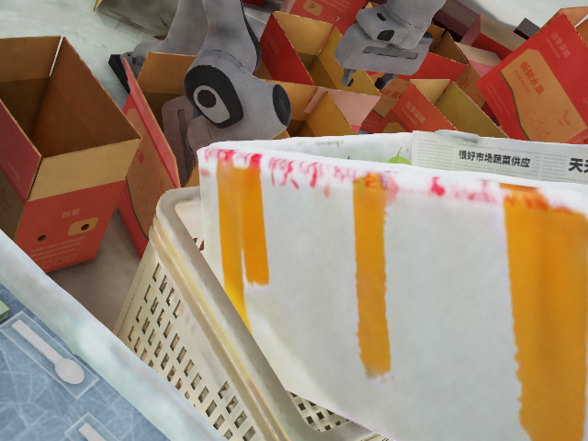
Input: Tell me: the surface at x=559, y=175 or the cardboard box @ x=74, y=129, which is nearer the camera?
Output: The surface at x=559, y=175.
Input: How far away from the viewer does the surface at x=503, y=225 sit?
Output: Approximately 620 millimetres.
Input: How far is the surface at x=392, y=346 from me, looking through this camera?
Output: Approximately 737 millimetres.
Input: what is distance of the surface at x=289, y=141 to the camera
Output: Approximately 1028 millimetres.
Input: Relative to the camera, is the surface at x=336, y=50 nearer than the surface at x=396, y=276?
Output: No.
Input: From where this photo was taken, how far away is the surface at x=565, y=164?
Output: Approximately 1002 millimetres.
